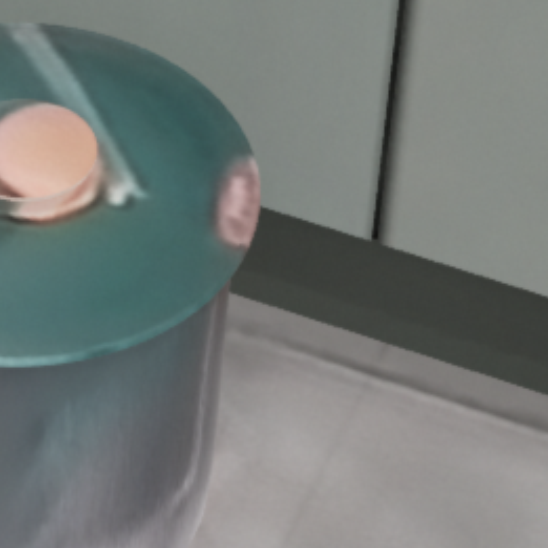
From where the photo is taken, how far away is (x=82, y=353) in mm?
1744

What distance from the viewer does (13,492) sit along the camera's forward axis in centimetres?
183.2

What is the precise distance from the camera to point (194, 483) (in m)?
1.937

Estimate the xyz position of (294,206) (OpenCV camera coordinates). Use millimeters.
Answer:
(14, -45, 2051)

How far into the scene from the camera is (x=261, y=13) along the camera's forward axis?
76.68 inches

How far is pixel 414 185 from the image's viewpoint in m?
1.997

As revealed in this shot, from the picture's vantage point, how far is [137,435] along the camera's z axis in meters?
1.837

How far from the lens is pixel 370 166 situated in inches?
78.78

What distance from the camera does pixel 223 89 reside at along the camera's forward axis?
6.574ft

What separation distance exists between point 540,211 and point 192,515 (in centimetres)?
29.4

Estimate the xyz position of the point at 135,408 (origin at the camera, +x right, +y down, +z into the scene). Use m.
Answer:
(-0.081, 0.079, 1.817)

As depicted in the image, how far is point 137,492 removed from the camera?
187.6 cm

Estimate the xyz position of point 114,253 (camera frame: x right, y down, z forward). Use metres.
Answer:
(-0.093, -0.012, 1.795)
